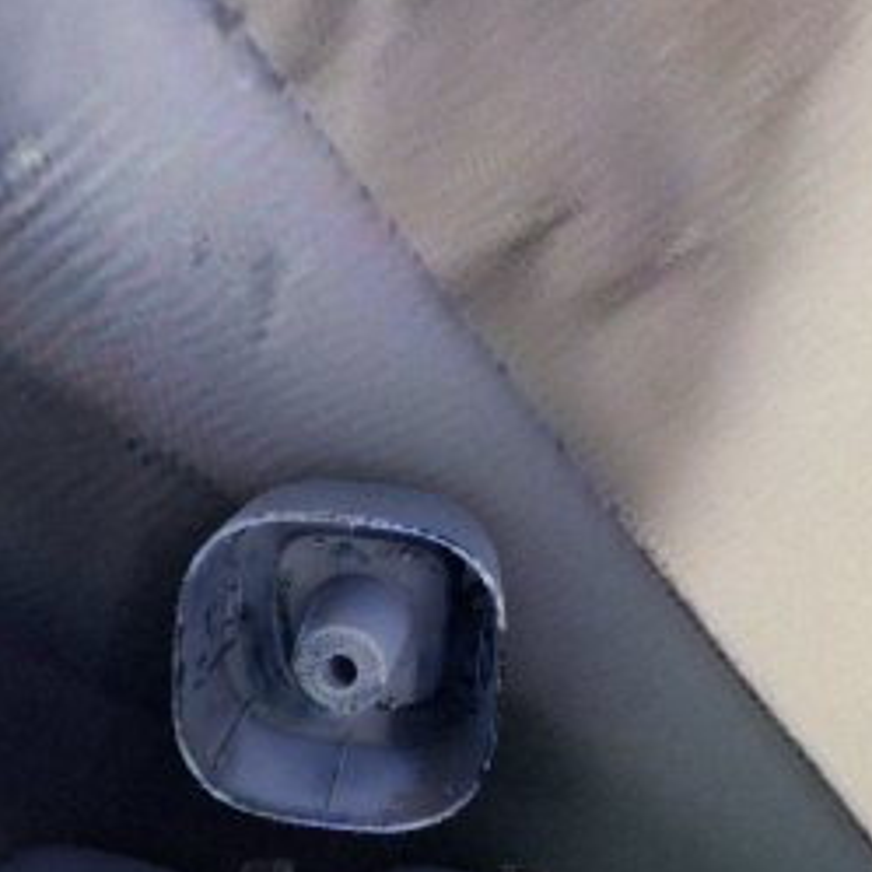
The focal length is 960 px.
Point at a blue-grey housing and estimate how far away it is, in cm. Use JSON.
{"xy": [278, 625], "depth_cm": 27.2}
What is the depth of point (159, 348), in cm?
26.6
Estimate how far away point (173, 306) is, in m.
0.26
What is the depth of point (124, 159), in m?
0.26
